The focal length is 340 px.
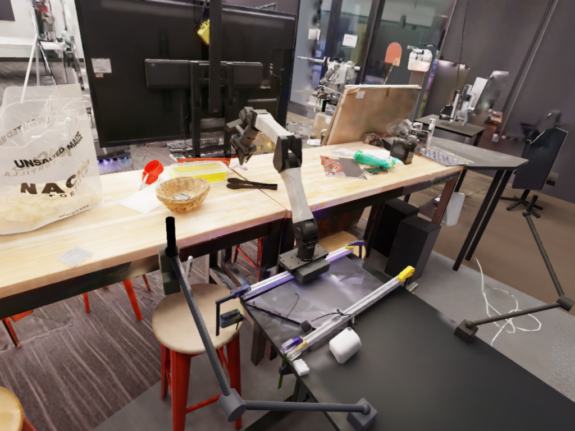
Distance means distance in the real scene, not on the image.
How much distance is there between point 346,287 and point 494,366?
1.682ft

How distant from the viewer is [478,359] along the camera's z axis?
3.466 ft

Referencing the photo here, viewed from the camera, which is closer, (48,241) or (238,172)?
(48,241)

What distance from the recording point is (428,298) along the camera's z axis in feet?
8.072

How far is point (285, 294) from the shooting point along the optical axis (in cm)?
118.5

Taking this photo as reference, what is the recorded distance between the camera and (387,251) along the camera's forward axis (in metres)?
2.825

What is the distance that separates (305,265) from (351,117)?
130.1 cm

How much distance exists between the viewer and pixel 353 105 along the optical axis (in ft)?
6.948

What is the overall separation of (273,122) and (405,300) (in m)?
0.837

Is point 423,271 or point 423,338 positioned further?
point 423,271

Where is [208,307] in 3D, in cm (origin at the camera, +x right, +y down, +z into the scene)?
(-30.2, 35.1, 127.6)

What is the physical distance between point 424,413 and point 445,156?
1775mm

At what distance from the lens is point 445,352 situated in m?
1.066

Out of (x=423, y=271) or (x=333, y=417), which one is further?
(x=423, y=271)

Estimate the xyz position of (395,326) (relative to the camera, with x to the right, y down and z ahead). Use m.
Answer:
(0.363, 0.376, 1.133)

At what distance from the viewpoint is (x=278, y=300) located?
115.5 centimetres

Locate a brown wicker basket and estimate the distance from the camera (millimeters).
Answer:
[196, 192], 1339 millimeters

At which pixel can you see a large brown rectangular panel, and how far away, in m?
(397,104), 2.375 m

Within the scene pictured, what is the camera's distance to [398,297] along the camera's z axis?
126.5cm
